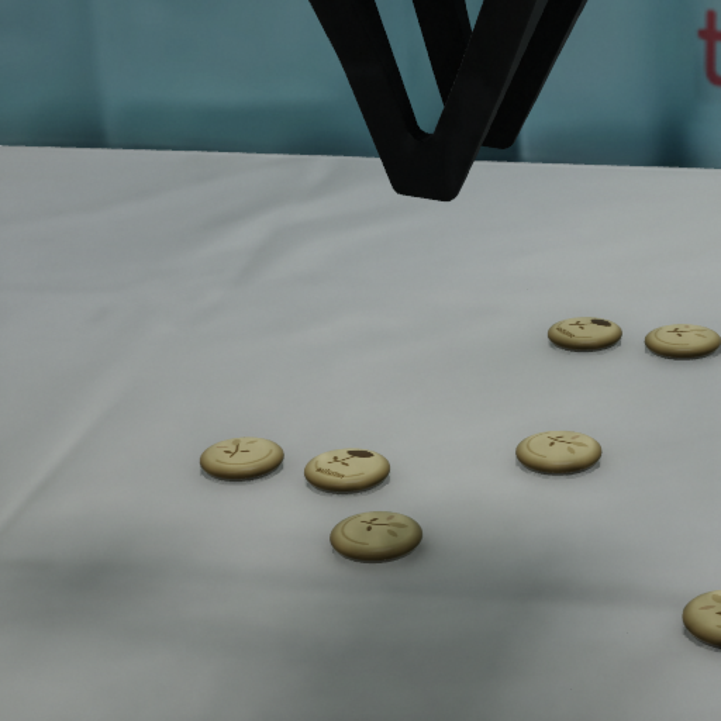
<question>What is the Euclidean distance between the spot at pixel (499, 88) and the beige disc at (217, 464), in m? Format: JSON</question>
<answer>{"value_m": 0.185}</answer>
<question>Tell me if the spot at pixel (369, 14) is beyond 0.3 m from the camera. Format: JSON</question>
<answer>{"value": true}</answer>
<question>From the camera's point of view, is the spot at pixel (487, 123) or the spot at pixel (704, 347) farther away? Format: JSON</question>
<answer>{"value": "spot at pixel (704, 347)"}</answer>
